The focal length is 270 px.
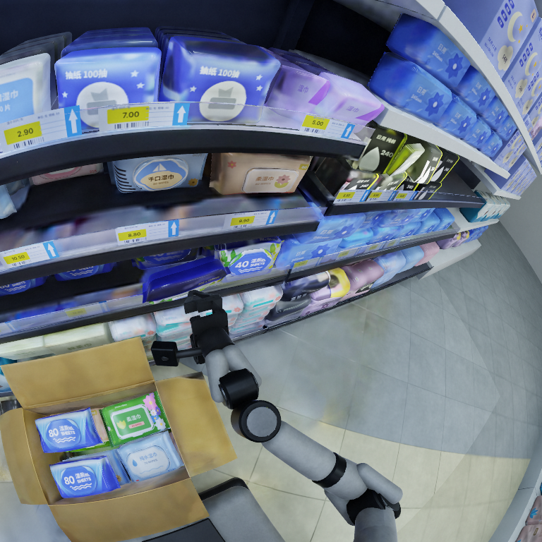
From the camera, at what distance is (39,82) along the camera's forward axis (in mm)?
144

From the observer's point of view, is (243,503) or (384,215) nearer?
(243,503)

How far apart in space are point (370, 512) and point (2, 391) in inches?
38.66

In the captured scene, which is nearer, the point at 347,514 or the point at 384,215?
the point at 347,514

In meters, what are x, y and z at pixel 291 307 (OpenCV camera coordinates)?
(0.066, 0.115, 0.837)

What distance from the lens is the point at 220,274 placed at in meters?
0.539

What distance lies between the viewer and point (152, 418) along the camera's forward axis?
595 millimetres

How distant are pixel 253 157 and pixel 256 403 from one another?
0.402 metres

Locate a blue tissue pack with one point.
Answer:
[143,41]

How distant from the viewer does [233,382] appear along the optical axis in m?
0.371

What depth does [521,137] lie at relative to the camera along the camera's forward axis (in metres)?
0.636

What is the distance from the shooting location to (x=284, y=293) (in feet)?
2.656

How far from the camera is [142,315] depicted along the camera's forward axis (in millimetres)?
589

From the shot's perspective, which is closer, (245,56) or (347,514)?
(245,56)

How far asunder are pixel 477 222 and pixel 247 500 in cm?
198.1

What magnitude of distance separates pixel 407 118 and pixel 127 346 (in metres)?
0.719

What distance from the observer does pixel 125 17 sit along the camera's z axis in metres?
0.304

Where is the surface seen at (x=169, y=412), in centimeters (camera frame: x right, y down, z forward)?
(-24.1, 33.5, 53.9)
